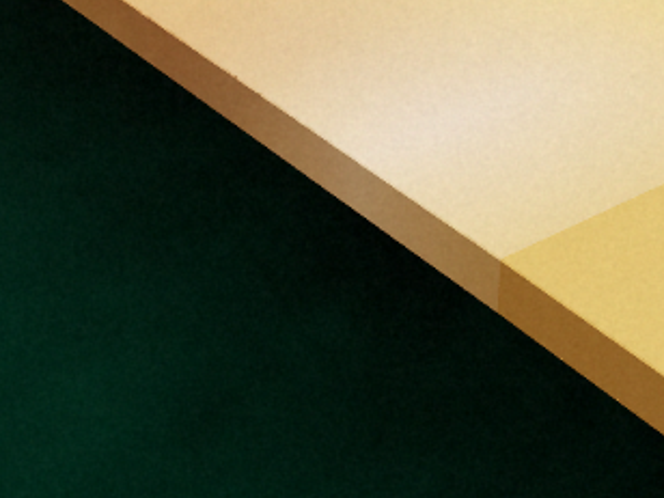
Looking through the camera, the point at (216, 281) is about 2.29 m away.
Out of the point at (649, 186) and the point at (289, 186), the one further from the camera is the point at (289, 186).
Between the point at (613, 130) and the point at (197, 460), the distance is 0.98 m.
